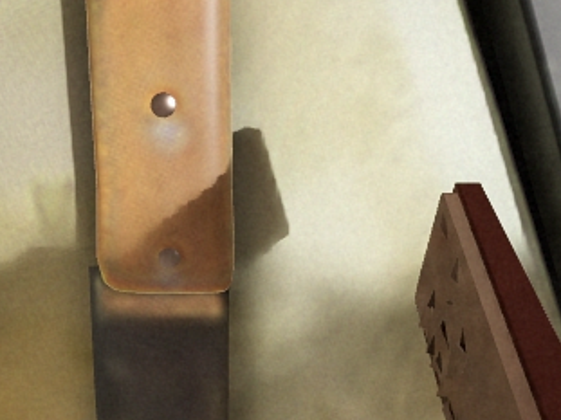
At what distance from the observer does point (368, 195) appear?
15.3cm

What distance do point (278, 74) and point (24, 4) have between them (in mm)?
49

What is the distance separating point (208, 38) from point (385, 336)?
7.3 centimetres

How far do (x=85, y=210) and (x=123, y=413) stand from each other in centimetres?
4.4

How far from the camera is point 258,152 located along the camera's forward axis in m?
0.149

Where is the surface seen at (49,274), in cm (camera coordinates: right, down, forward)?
(-4.7, 1.3, 15.3)

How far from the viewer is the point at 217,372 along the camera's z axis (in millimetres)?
157

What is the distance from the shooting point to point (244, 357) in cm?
16.2

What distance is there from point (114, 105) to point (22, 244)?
0.127 ft

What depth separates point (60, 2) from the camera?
0.137m

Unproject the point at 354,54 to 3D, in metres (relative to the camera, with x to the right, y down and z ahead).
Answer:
(0.014, -0.029, 0.145)

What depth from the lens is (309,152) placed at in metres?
0.150

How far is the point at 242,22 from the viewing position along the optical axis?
141mm

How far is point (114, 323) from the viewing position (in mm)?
151

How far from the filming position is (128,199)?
0.451 ft

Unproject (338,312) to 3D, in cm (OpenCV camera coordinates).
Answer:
(1.2, 2.1, 16.0)
